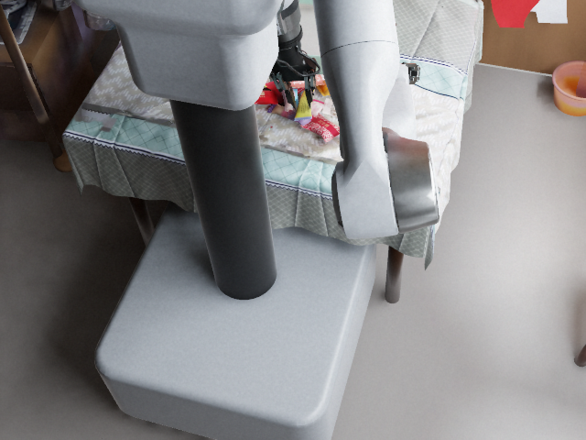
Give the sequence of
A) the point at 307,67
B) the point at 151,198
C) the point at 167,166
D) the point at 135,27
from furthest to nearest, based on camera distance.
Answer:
the point at 151,198, the point at 167,166, the point at 307,67, the point at 135,27

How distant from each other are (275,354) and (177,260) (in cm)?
31.0

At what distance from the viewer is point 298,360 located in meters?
1.449

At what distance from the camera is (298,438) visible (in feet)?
4.668

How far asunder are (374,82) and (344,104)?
0.127ft

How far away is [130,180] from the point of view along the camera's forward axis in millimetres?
1616

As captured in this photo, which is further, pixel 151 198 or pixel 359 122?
pixel 151 198

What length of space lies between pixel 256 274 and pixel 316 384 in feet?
0.785

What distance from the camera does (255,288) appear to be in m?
1.512

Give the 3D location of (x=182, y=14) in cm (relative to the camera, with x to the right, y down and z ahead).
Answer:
(-13.5, -25.2, 92.6)

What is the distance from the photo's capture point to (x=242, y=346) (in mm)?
1473

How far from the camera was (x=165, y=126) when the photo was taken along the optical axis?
1.568 metres

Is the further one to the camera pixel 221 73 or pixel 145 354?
pixel 145 354

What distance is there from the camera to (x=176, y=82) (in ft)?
3.491

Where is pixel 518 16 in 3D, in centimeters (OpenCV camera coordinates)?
(55.7, -50.2, 186.7)

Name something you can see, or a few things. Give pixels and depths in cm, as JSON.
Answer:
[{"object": "red floral packet", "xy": [320, 121], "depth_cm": 153.2}]

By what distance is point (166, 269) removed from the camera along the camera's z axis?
1.595 metres

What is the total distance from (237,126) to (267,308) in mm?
486
